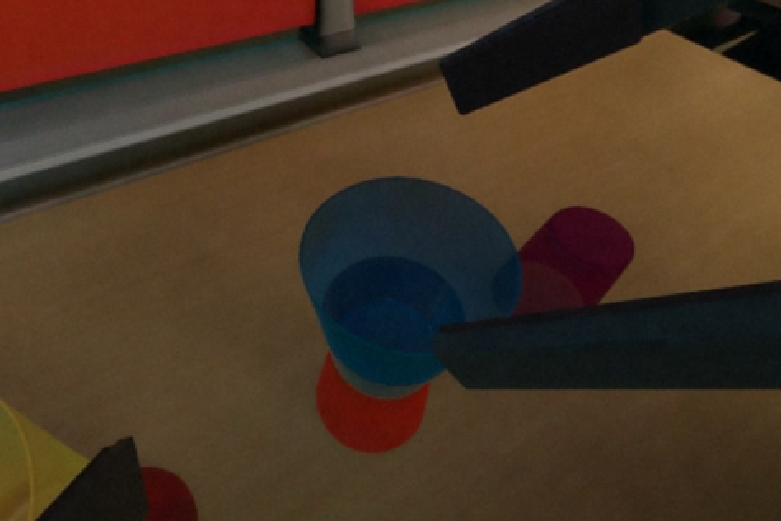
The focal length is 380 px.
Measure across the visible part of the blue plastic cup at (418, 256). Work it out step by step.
Physical size ~ 7.9 cm
Endpoints: (324, 335), (480, 205)
Apparent size = sqrt((480 - 324)**2 + (335 - 205)**2) = 203 px
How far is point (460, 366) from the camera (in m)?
0.072
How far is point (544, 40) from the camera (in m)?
0.114
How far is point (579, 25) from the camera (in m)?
0.110
